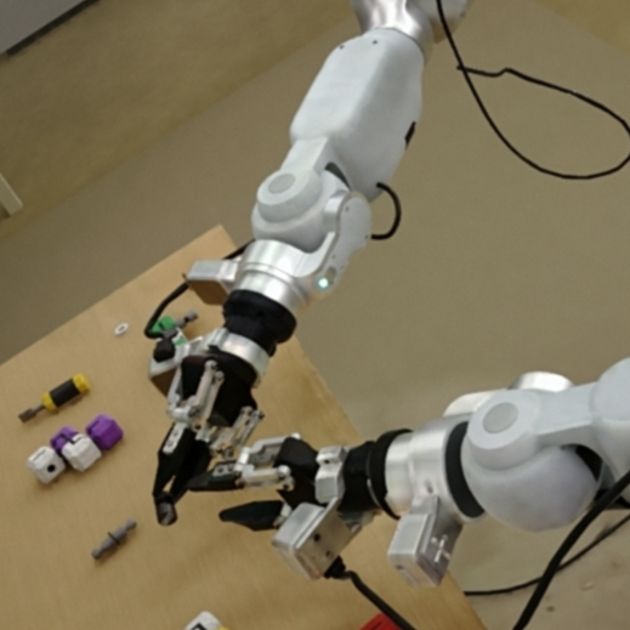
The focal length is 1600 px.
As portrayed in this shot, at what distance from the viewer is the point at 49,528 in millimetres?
1620

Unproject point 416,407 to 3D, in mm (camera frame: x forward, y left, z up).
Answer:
(2759, -176, -159)

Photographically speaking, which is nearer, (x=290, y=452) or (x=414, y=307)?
(x=290, y=452)

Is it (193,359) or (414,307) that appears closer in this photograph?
(193,359)

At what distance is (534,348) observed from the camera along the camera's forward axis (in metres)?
2.723

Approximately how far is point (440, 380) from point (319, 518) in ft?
5.362

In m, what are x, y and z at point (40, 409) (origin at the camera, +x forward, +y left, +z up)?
(1.795, 0.307, -0.106)

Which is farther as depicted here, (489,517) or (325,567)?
(489,517)

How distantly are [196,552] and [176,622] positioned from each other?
82 mm

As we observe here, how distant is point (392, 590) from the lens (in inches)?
51.28

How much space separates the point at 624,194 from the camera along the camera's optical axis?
2.946m

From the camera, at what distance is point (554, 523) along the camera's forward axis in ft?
3.597

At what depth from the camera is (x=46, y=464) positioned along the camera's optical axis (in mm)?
1672

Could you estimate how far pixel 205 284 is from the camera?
1.463m

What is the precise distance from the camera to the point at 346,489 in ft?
3.885

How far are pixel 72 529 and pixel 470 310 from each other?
1425 millimetres

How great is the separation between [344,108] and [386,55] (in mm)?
88

